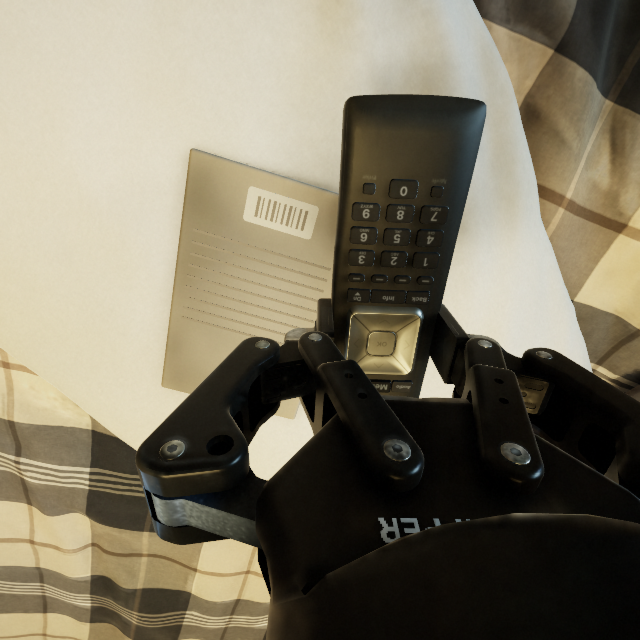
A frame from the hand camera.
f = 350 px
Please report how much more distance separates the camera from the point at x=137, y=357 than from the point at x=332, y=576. The front-to-back separation from the point at x=332, y=576 back to the point at x=137, y=357 is 8.7 in.
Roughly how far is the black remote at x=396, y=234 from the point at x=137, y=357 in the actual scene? The black remote at x=396, y=234 and the point at x=137, y=357 sit about 8.8 in from each other.
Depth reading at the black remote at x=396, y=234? The estimated depth of the black remote at x=396, y=234 from the camera is 5.3 in.
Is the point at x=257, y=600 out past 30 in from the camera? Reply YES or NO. NO
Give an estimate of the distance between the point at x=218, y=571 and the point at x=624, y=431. Taking depth into account, the point at x=218, y=571 and the point at x=624, y=431 are 23.5 in apart.
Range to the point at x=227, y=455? From where the picture was taken, the point at x=227, y=455 is about 3.0 in away.
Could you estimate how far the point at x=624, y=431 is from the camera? Measured from the camera, the point at x=624, y=431 is 3.6 in away.
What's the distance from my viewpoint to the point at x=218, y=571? Measured from the camera, the point at x=218, y=571 is 20.4 in away.
